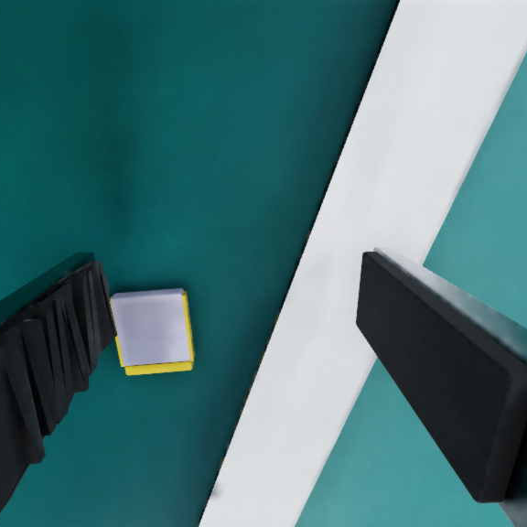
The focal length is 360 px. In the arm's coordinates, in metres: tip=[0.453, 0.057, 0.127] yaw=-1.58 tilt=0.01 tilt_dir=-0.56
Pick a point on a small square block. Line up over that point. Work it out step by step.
Small square block: at (141, 339)
Going straight down, the gripper lands at: (235, 257)
Offset right in the image: about -0.030 m
Offset up in the image: about -0.025 m
Image right, in the arm's axes = (cos(yaw), sin(yaw)) = (cos(-1.58), sin(-1.58)) = (-0.009, -1.000)
Image up, in the arm's axes = (-sin(yaw), cos(yaw)) = (1.000, -0.009)
Move = offset right * image right + offset up * image up = -0.030 * (-0.009, -1.000) + (-0.025) * (1.000, -0.009) = (-0.025, 0.030) m
Target = tip + move = (0.453, 0.057) + (-0.025, 0.030) = (0.428, 0.087) m
Length of the move = sqrt((-0.025)^2 + 0.030^2) = 0.039 m
Lined up before the move (within 0.02 m)? 0.039 >= 0.02, so no
